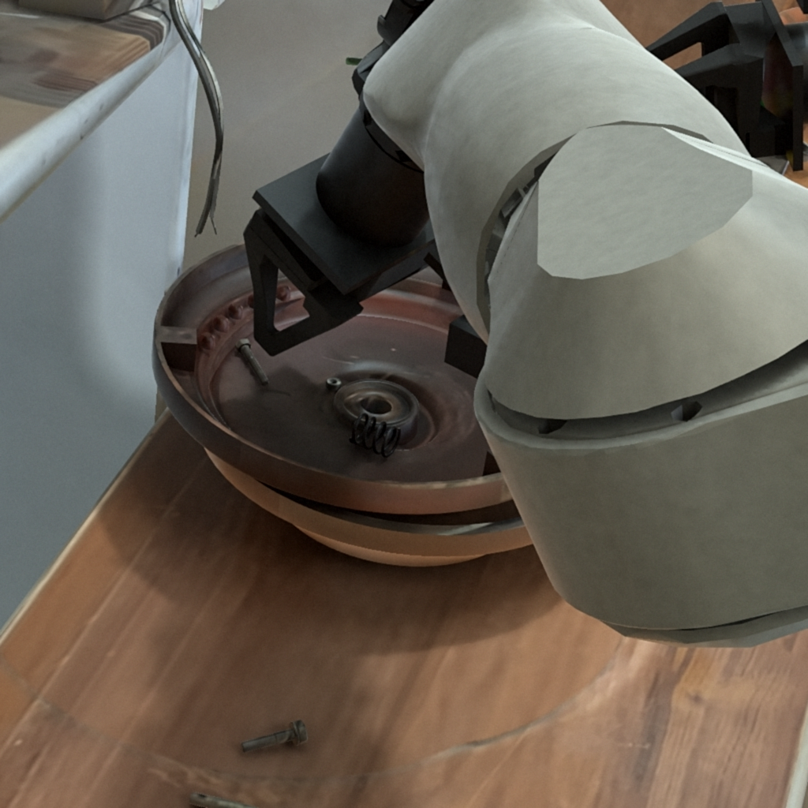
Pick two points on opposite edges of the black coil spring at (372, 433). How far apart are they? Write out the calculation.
Physical span ~ 2.5 cm
Endpoints: (353, 425), (397, 444)
Span in pixels = sqrt((397 - 353)**2 + (444 - 425)**2) = 48 px
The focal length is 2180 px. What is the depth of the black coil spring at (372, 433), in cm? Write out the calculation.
Distance = focal length * physical span / span in pixels = 2180 * 2.5 / 48 = 113.5 cm
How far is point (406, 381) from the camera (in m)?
1.158
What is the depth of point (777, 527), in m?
0.516
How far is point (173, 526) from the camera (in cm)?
109.3
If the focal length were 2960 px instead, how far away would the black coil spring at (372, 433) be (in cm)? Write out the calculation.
Distance = focal length * physical span / span in pixels = 2960 * 2.5 / 48 = 154.2 cm
